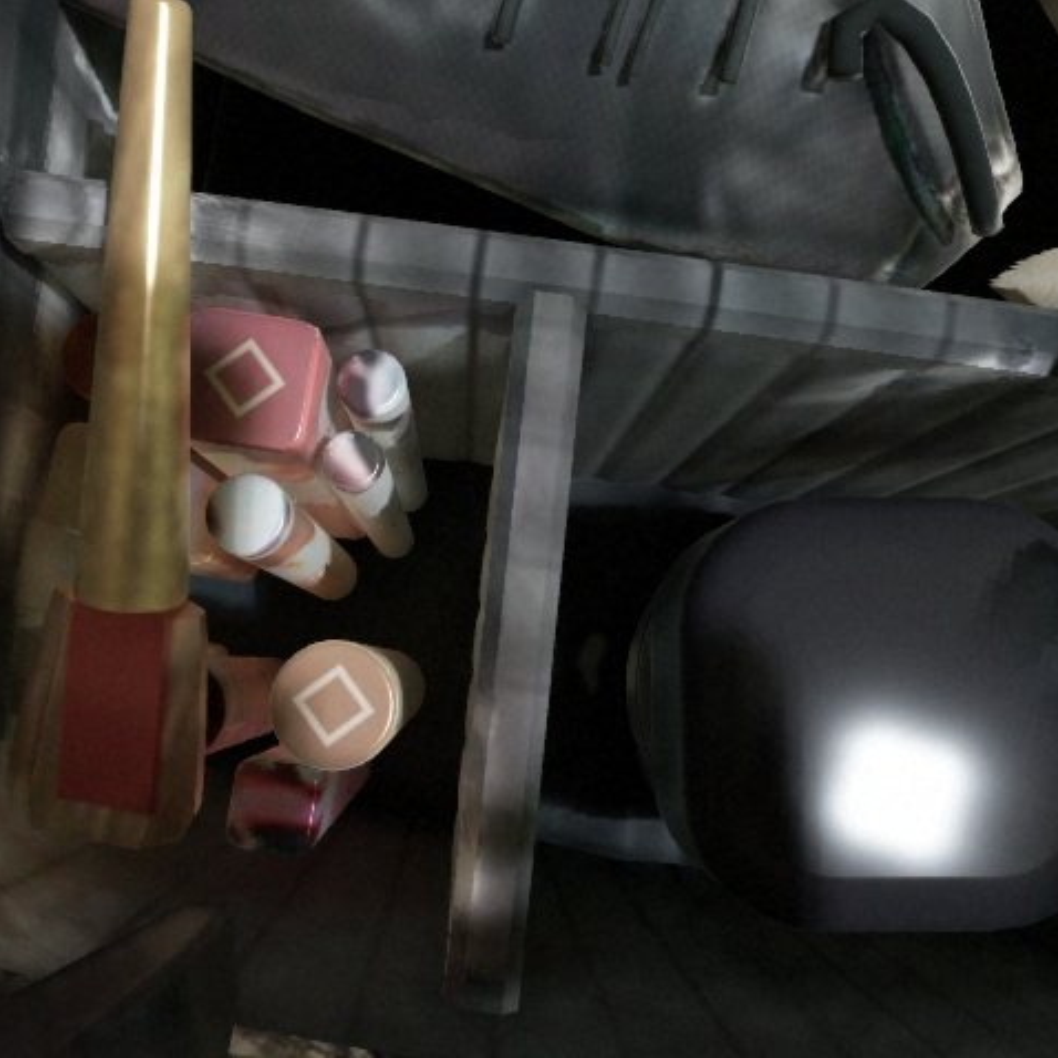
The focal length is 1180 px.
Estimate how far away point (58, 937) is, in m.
0.136
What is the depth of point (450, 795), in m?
0.273
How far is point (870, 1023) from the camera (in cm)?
16.7
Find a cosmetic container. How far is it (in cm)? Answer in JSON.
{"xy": [87, 771], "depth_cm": 15.4}
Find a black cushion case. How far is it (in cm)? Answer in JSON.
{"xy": [853, 780], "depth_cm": 18.0}
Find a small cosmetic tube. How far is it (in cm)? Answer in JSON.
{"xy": [237, 503], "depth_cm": 16.6}
